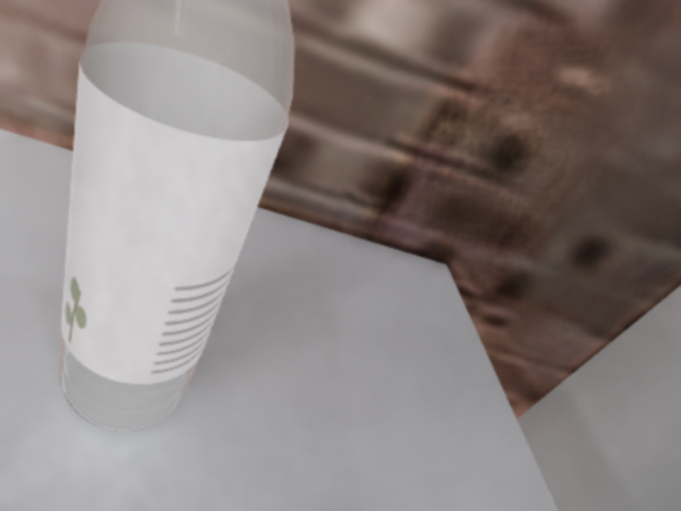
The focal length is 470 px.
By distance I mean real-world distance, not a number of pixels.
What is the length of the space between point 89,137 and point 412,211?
364mm

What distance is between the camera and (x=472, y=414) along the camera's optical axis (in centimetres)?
34.3

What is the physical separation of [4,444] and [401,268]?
355 mm

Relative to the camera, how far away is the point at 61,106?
0.38m

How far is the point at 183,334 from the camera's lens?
0.18 metres

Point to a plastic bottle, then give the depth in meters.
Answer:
[201,110], 0.126 meters

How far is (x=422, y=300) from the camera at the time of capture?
434 mm

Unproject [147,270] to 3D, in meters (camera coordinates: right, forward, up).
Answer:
(-0.069, 0.151, -0.007)

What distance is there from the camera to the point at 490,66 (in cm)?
40.6

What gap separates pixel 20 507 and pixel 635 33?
487mm

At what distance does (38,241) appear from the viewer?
0.28 m

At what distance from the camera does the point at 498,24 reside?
1.278ft

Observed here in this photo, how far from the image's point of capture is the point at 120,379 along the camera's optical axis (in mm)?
181

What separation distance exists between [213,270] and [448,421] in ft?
0.73

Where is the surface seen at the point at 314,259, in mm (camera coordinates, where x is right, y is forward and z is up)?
(-32, 411, -8)
